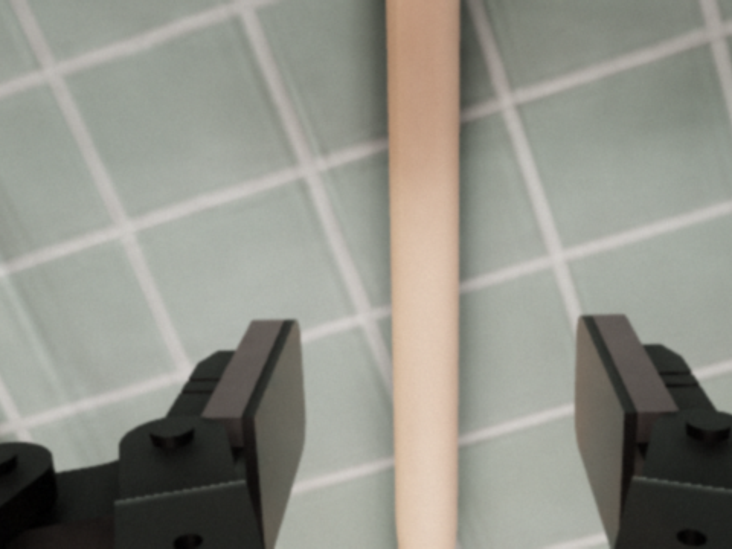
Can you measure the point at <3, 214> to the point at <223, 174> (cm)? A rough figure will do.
About 5 cm.

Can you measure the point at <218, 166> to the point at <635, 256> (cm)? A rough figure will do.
About 10 cm.

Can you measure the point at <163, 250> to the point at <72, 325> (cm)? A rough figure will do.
About 3 cm.

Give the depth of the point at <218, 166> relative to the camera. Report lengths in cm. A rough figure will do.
About 24 cm.

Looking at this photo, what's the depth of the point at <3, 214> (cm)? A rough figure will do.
About 24 cm.

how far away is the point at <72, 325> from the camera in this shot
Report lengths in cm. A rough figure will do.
About 25 cm.

